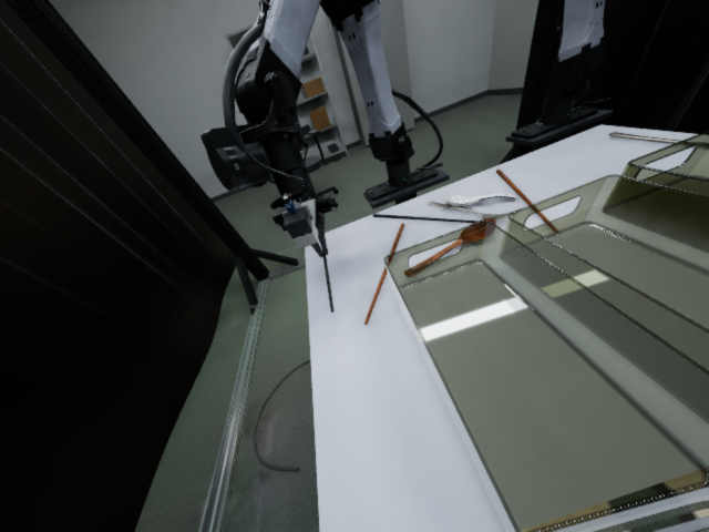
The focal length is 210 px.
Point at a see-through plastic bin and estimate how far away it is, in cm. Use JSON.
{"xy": [494, 335], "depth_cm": 24.6}
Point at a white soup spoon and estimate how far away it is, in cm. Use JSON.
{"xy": [462, 201], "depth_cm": 45.2}
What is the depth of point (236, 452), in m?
0.781
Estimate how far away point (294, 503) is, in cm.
65.0
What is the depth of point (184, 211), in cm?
156.3
